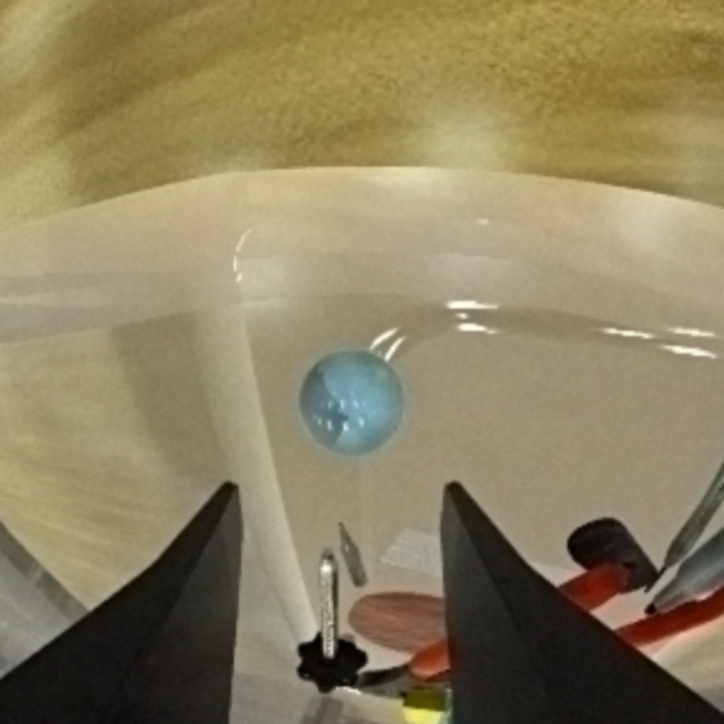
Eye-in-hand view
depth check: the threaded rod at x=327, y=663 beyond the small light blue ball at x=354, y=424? Yes.
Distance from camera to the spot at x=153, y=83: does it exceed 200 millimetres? No.
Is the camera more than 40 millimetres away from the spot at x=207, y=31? Yes.
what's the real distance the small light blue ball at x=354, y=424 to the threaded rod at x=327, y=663 Somewhere around 167 millimetres.
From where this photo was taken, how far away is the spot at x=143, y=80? The depth is 81 millimetres.
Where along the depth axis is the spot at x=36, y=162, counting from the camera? Looks like 98 millimetres.
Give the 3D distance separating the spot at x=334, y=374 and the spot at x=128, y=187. Around 71 millimetres.
